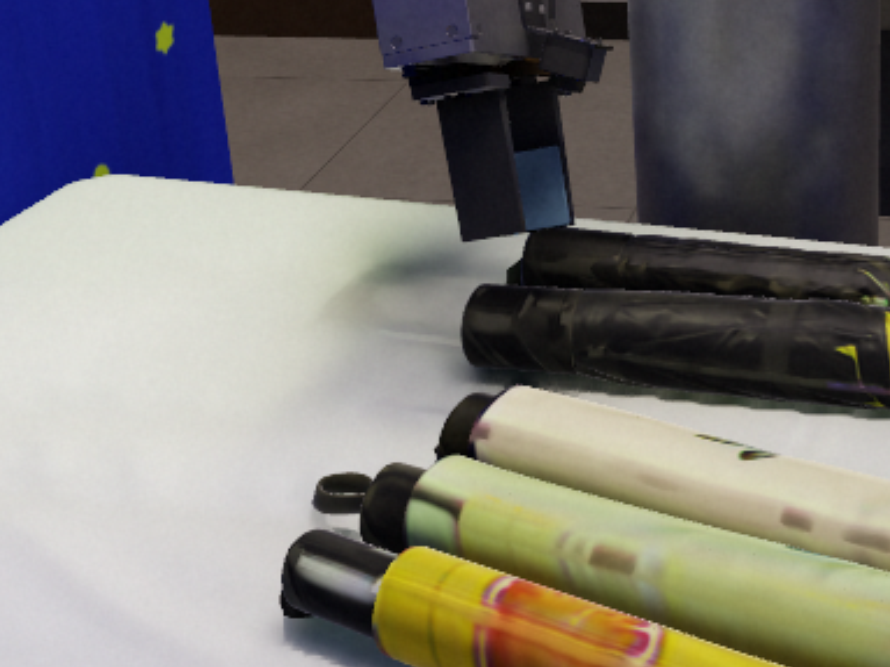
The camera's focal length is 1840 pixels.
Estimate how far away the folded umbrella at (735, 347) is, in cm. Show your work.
Actual size ≈ 4.8 cm
Edge pixels: (731, 394), (740, 295)
Apparent size = √((740 - 731)² + (394 - 295)²) = 99 px
Depth = focal length · actual size / apparent size = 1840 · 4.8 / 99 = 89.2 cm
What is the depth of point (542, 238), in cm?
96.8
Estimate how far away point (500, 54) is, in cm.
81.3
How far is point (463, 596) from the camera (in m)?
0.670
